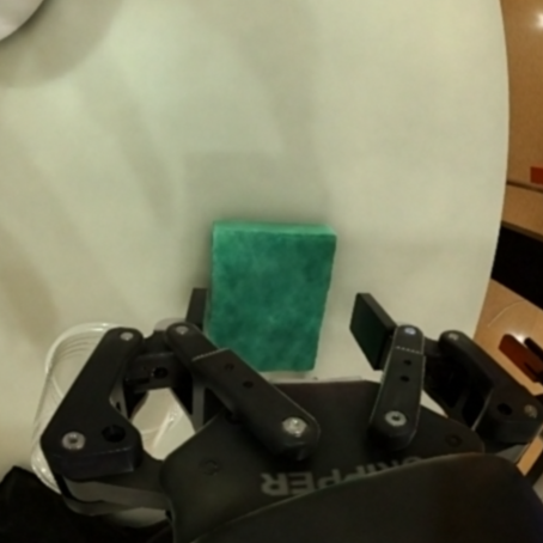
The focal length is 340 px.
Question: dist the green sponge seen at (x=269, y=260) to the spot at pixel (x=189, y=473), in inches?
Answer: Approximately 4.3 inches.

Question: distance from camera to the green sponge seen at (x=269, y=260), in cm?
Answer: I'd estimate 15.9 centimetres.

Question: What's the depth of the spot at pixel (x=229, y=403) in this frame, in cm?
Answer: I'd say 8.1 centimetres.

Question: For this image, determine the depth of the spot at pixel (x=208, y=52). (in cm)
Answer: Looks like 13.8 centimetres.

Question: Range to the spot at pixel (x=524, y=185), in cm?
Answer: Around 23.9 centimetres.

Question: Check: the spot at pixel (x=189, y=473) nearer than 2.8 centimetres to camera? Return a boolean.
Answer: False

